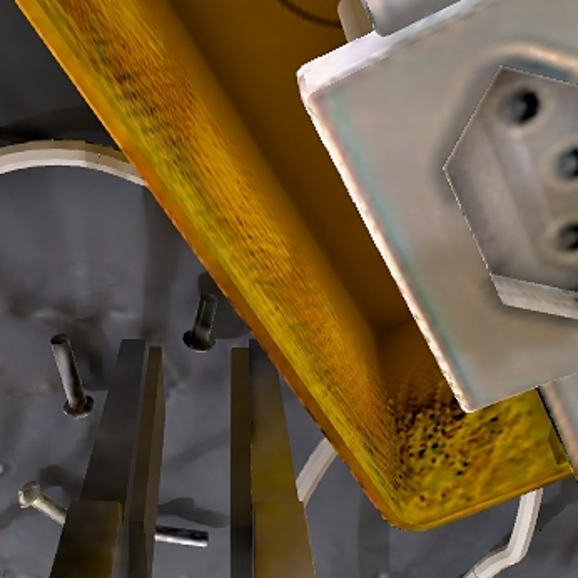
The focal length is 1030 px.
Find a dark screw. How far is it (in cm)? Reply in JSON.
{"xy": [207, 304], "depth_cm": 17.6}
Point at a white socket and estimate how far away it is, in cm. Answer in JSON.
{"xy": [448, 99], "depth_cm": 10.2}
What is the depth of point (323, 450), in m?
0.188
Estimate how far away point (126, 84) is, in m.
0.113
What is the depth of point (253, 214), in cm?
14.0
